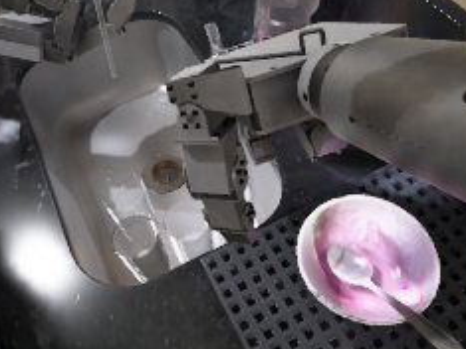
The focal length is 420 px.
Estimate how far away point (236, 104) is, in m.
0.229
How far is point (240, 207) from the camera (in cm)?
28.9
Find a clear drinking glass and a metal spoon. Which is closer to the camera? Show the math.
Clear drinking glass: pixel (123, 195), depth ≈ 64.7 cm
Metal spoon: pixel (340, 262), depth ≈ 44.1 cm
Compare the depths: 44.1 < 64.7
Closer: metal spoon
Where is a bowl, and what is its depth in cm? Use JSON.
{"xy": [381, 232], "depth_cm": 44.0}
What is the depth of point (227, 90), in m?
0.227
